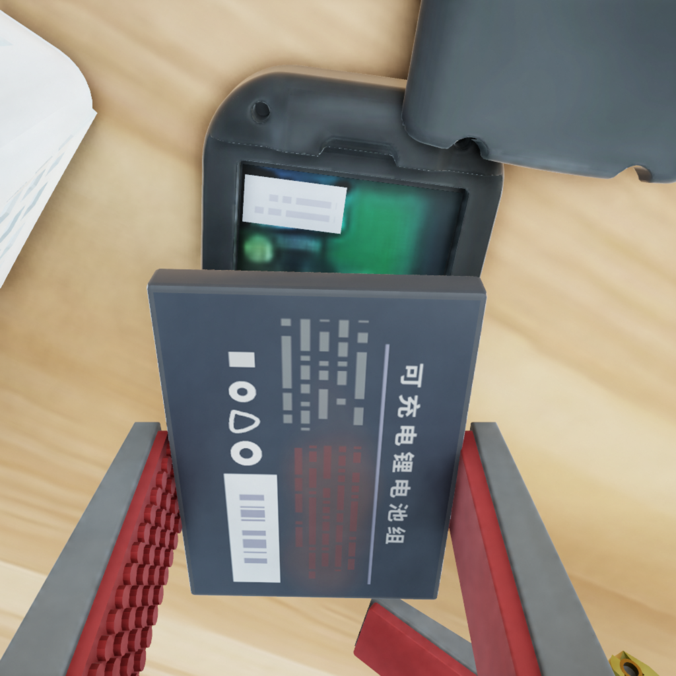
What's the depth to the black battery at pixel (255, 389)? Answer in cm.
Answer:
10.5 centimetres
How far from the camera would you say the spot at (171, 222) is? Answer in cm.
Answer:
17.0 centimetres
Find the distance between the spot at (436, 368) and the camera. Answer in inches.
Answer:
4.1 inches
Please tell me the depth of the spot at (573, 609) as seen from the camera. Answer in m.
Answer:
0.084 metres
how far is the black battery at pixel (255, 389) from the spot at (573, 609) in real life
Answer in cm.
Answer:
5.7 centimetres
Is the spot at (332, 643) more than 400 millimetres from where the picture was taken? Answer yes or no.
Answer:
No
